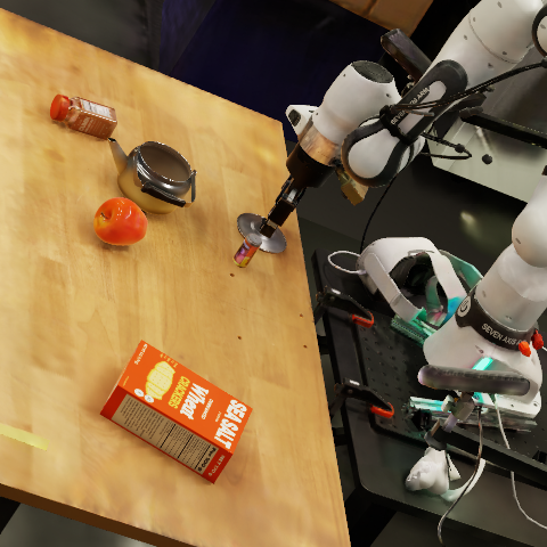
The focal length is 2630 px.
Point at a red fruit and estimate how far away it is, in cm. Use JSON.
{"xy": [123, 225], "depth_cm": 412.3}
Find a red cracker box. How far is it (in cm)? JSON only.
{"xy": [197, 425], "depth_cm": 383.2}
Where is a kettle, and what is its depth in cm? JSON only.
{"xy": [156, 186], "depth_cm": 425.7}
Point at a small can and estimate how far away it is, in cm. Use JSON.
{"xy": [255, 242], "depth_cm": 429.8}
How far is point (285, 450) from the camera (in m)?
4.016
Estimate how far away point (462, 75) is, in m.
4.113
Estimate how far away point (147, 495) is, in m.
3.755
